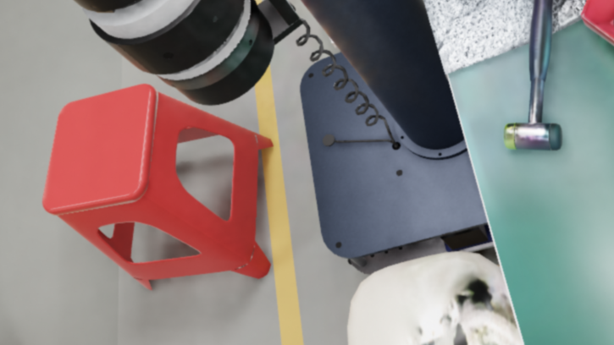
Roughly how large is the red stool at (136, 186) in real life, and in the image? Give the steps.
True span: about 51.5 cm
Edge pixels: (44, 184), (257, 189)
Apparent span = sqrt((257 - 44)^2 + (189 - 184)^2) = 213 px
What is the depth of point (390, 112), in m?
1.332
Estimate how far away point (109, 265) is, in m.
2.026
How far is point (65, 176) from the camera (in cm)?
158.6
